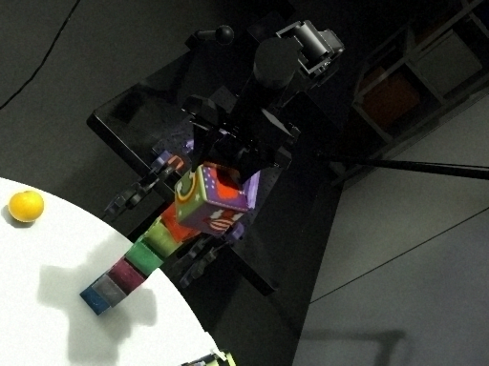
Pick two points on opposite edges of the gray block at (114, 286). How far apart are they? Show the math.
Real size ≈ 5.6 cm
Endpoints: (103, 274), (125, 297)
Size in pixels = √((125 − 103)² + (297 − 274)²) = 32 px
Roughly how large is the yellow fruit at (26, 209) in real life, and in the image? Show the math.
Real size ≈ 5.7 cm
Endpoints: (26, 190), (26, 222)
Size in pixels = 222 − 190 = 32 px
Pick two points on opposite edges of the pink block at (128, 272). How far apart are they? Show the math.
Real size ≈ 5.6 cm
Endpoints: (117, 262), (141, 284)
Size in pixels = √((141 − 117)² + (284 − 262)²) = 33 px
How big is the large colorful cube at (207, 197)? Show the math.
Real size ≈ 11.6 cm
Endpoints: (174, 188), (247, 208)
Size in pixels = √((247 − 174)² + (208 − 188)²) = 76 px
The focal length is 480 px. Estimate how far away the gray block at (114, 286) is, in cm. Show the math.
Distance = focal length × real size ÷ size in pixels = 480 × 5.6 ÷ 32 = 84.0 cm
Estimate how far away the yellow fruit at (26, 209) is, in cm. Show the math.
Distance = focal length × real size ÷ size in pixels = 480 × 5.7 ÷ 32 = 85.5 cm
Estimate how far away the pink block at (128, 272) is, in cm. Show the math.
Distance = focal length × real size ÷ size in pixels = 480 × 5.6 ÷ 33 = 81.5 cm
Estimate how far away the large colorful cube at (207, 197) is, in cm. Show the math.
Distance = focal length × real size ÷ size in pixels = 480 × 11.6 ÷ 76 = 73.3 cm
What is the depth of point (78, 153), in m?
2.100
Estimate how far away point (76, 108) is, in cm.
224.8
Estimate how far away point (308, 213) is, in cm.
143.4
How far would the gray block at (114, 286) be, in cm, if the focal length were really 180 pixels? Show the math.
Distance = focal length × real size ÷ size in pixels = 180 × 5.6 ÷ 32 = 31.5 cm
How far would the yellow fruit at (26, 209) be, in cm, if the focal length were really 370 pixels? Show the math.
Distance = focal length × real size ÷ size in pixels = 370 × 5.7 ÷ 32 = 65.9 cm
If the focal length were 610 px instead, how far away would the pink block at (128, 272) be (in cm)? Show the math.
Distance = focal length × real size ÷ size in pixels = 610 × 5.6 ÷ 33 = 103.5 cm
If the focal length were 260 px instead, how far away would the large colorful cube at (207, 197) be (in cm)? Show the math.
Distance = focal length × real size ÷ size in pixels = 260 × 11.6 ÷ 76 = 39.7 cm
